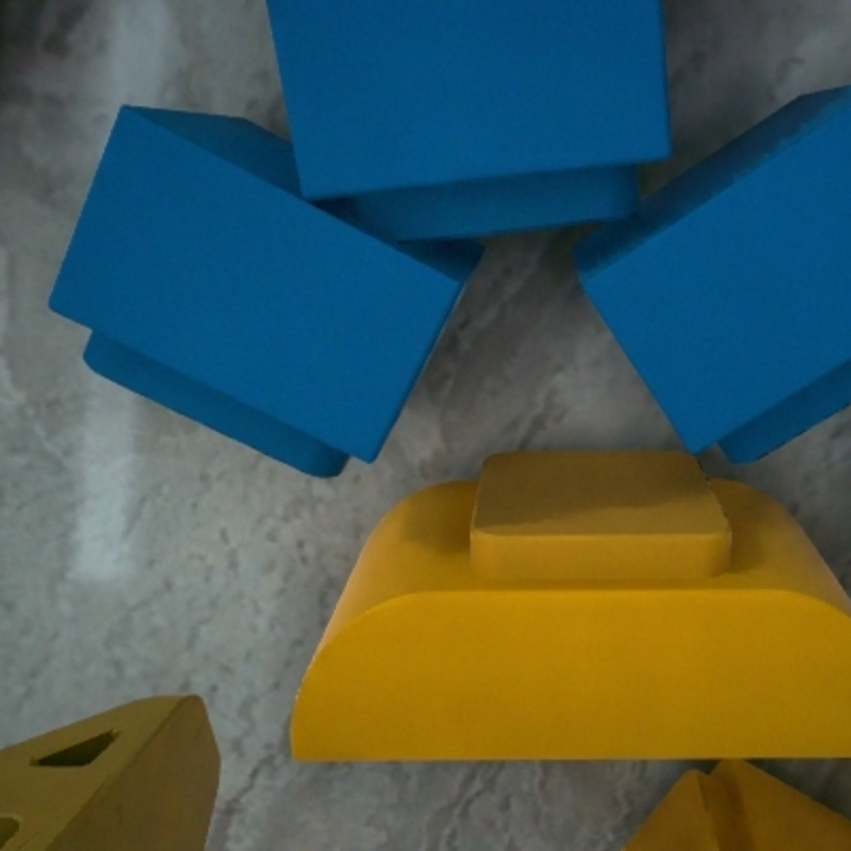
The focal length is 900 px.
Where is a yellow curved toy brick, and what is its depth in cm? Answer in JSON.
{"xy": [681, 613], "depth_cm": 8.8}
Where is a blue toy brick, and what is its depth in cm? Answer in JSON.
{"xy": [724, 303], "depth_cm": 7.9}
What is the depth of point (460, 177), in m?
0.076
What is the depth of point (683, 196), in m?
0.088
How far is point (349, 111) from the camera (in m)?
0.074
